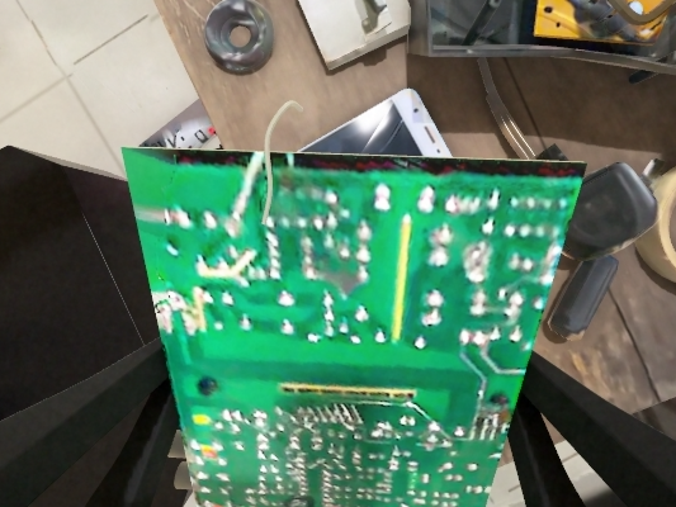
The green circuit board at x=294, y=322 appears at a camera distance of 0.088 metres.
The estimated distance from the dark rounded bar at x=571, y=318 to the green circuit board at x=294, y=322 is 0.207 metres.
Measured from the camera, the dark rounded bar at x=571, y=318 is 0.223 metres away.
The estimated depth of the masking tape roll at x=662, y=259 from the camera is 0.223 metres.
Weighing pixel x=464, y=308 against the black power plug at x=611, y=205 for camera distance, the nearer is pixel x=464, y=308.
